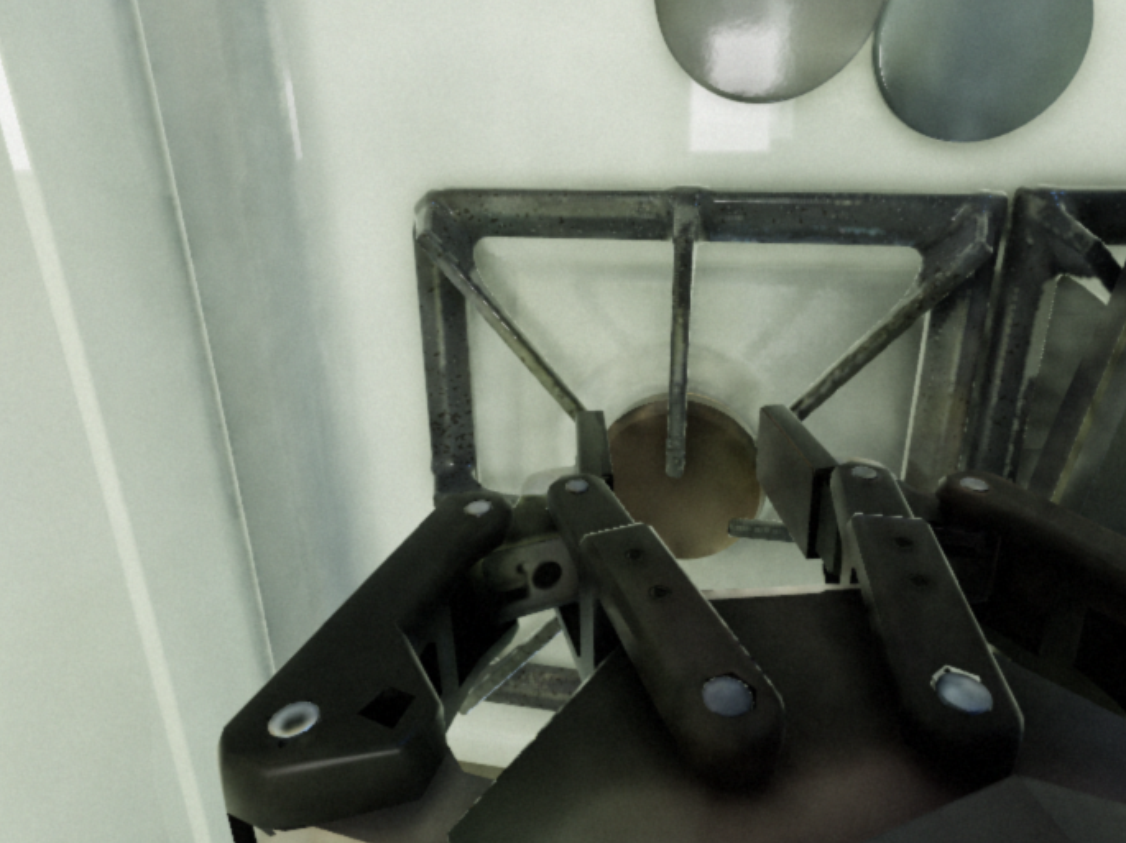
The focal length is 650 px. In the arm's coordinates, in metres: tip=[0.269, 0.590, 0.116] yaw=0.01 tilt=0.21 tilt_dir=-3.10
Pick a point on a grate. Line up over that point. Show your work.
Grate: at (962, 253)
Going straight down, the gripper lands at: (685, 356)
Gap right in the picture ~ 0.090 m
Gap up in the picture ~ 0.040 m
Picture right, in the arm's axes = (cos(yaw), sin(yaw)) = (cos(0.01), sin(0.01)) = (1.000, 0.010)
Picture up, in the arm's axes = (-sin(yaw), cos(yaw)) = (-0.010, 1.000)
Move = gap right * picture right + gap up * picture up = 0.090 * (1.000, 0.010) + 0.040 * (-0.010, 1.000) = (0.090, 0.041) m
Target = tip + move = (0.269, 0.590) + (0.090, 0.041) = (0.359, 0.631) m
Length of the move = sqrt(0.090**2 + 0.041**2) = 0.099 m
Lined up already (within 0.02 m)? 0.099 >= 0.02, so no
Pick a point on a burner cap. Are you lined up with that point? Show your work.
Burner cap: at (766, 23)
Going straight down, the gripper lands at: (685, 356)
Gap right in the picture ~ 0.024 m
Gap up in the picture ~ 0.116 m
Picture right, in the arm's axes = (cos(yaw), sin(yaw)) = (cos(0.01), sin(0.01)) = (1.000, 0.010)
Picture up, in the arm's axes = (-sin(yaw), cos(yaw)) = (-0.010, 1.000)
Move = gap right * picture right + gap up * picture up = 0.024 * (1.000, 0.010) + 0.116 * (-0.010, 1.000) = (0.023, 0.116) m
Target = tip + move = (0.269, 0.590) + (0.023, 0.116) = (0.292, 0.706) m
Length of the move = sqrt(0.023**2 + 0.116**2) = 0.118 m
Lined up (within 0.02 m)? 0.118 >= 0.02, so no
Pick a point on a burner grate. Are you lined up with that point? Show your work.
Burner grate: at (1069, 244)
Going straight down, the gripper lands at: (685, 356)
Gap right in the picture ~ 0.123 m
Gap up in the picture ~ 0.043 m
Picture right, in the arm's axes = (cos(yaw), sin(yaw)) = (cos(0.01), sin(0.01)) = (1.000, 0.010)
Picture up, in the arm's axes = (-sin(yaw), cos(yaw)) = (-0.010, 1.000)
Move = gap right * picture right + gap up * picture up = 0.123 * (1.000, 0.010) + 0.043 * (-0.010, 1.000) = (0.123, 0.044) m
Target = tip + move = (0.269, 0.590) + (0.123, 0.044) = (0.392, 0.634) m
Length of the move = sqrt(0.123**2 + 0.044**2) = 0.131 m
Lined up (within 0.02 m)? 0.131 >= 0.02, so no
